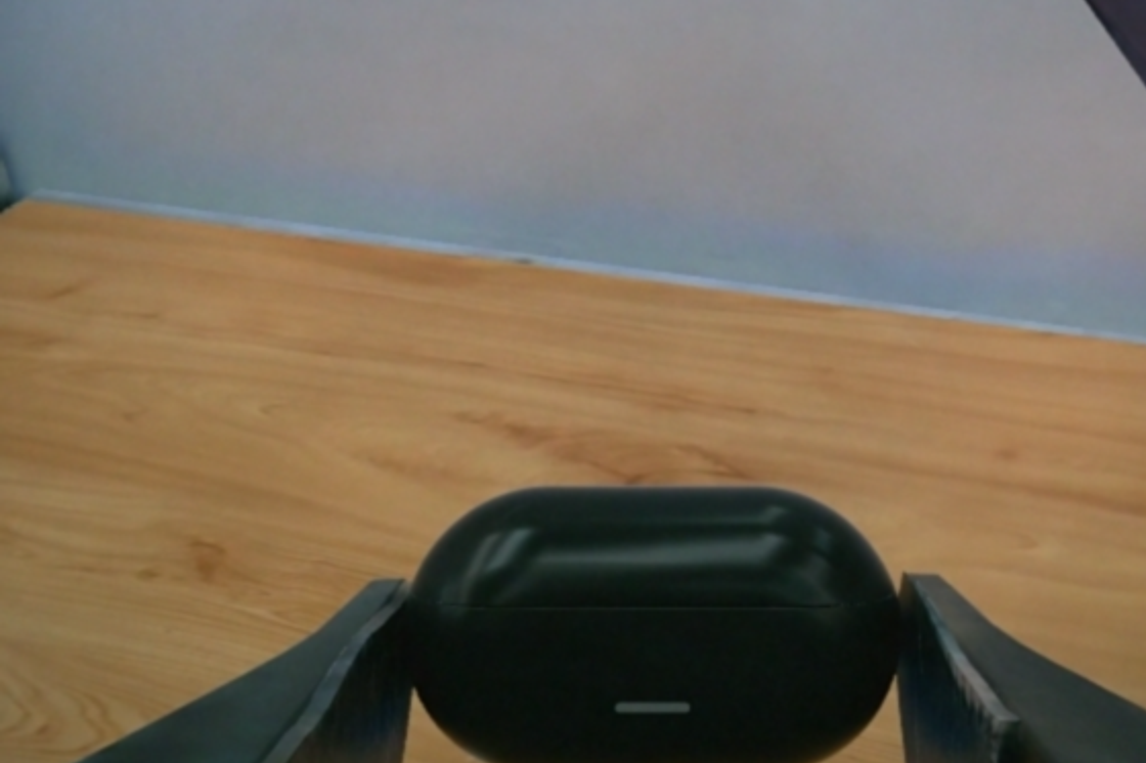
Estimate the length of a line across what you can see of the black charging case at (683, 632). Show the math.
Physical size ≈ 6.6 cm
Edge pixels: (405, 632), (901, 632)
Size in pixels = 901 - 405 = 496 px
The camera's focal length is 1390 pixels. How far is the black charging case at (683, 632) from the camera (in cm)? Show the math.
Distance from the camera = focal length * physical size / size in pixels = 1390 * 6.6 / 496 = 18.5 cm
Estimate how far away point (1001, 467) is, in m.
0.527
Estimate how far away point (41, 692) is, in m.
0.449
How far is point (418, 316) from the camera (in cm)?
64.9
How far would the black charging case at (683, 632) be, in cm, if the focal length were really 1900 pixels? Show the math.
Distance from the camera = focal length * physical size / size in pixels = 1900 * 6.6 / 496 = 25.3 cm
